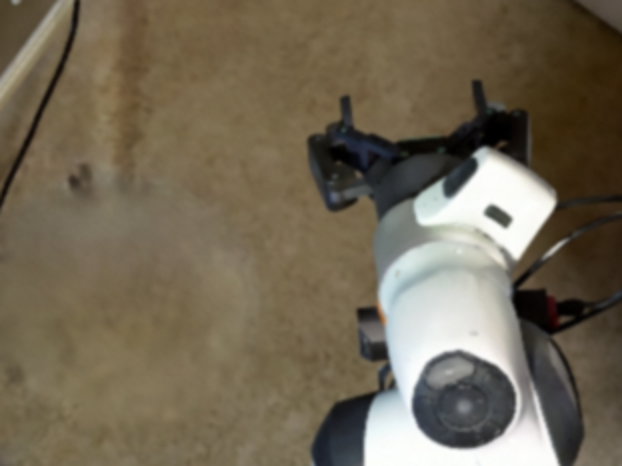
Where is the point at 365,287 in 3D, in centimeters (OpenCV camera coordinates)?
(5.0, 5.0, 490.3)

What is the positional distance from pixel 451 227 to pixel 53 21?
1.437 meters

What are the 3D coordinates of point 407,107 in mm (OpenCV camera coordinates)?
(90, -118, 4925)

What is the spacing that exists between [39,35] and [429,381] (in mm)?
1525

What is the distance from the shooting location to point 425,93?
16.164 feet

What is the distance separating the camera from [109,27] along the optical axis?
4934 millimetres

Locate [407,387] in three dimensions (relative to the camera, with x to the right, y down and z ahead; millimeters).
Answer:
(62, 100, 3415)

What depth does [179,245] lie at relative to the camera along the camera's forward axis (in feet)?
16.099

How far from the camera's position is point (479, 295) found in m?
3.437

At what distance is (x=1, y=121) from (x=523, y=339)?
151.9 centimetres

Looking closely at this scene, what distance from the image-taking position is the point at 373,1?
194.41 inches

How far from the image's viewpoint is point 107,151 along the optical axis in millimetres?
4918

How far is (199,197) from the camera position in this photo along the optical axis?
491.3 cm

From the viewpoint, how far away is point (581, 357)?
192.71 inches

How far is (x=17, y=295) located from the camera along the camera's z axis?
490.0 cm
